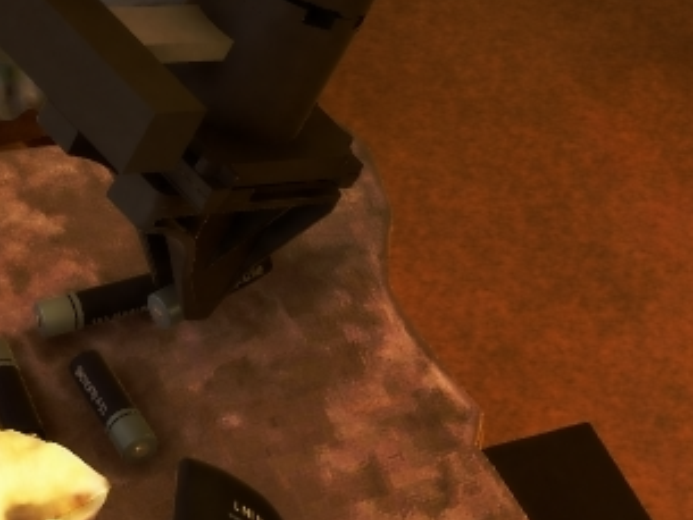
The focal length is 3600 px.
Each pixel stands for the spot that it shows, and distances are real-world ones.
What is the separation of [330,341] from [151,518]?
11.3cm

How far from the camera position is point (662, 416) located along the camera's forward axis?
2138mm

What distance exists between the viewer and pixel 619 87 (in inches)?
92.59

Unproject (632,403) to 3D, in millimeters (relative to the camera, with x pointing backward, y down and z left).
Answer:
(-2145, 85, -170)

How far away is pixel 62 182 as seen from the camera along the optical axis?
4.624 ft

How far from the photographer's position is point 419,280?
2210mm

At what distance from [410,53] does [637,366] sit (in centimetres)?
31.1

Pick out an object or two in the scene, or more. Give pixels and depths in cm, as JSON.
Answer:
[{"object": "battery", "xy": [139, 446], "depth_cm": 129.6}]

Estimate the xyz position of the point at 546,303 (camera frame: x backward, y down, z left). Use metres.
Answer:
(-2.202, 0.026, -0.122)

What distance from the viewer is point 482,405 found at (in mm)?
2136

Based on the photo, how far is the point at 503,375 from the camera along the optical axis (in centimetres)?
215.5

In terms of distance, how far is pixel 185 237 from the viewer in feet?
4.046

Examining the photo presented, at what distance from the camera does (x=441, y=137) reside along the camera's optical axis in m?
2.306
